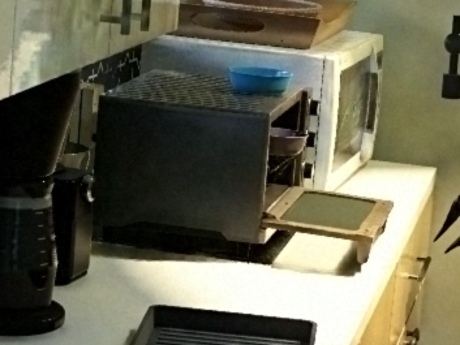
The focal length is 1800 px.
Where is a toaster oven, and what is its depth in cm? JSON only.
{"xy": [176, 154], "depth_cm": 305.5}
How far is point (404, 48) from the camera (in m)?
4.110
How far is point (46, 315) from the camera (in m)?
2.532
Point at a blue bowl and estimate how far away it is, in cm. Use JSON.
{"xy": [275, 80], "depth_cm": 320.2}
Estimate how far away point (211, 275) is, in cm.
295.0
